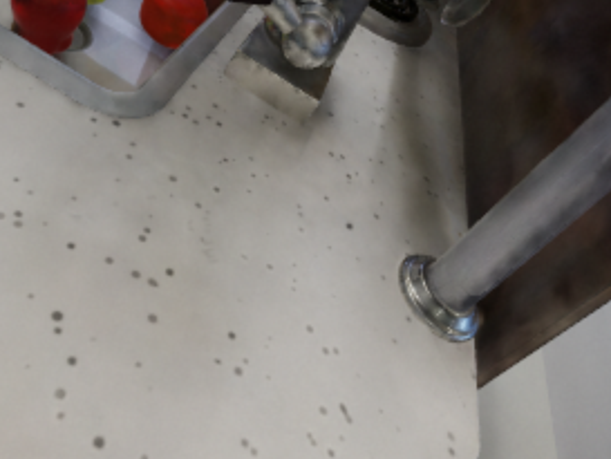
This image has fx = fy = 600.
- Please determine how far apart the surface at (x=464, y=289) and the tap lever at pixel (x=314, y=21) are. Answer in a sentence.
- The surface at (x=464, y=289) and the tap lever at pixel (x=314, y=21) sit about 14.0 cm from each other.
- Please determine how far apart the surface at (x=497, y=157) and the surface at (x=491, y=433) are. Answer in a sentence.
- The surface at (x=497, y=157) and the surface at (x=491, y=433) sit about 86.8 cm from each other.
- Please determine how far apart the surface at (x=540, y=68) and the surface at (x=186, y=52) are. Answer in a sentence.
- The surface at (x=540, y=68) and the surface at (x=186, y=52) sit about 21.9 cm from each other.
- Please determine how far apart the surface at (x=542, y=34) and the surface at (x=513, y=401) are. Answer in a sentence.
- The surface at (x=542, y=34) and the surface at (x=513, y=401) sit about 94.5 cm from each other.
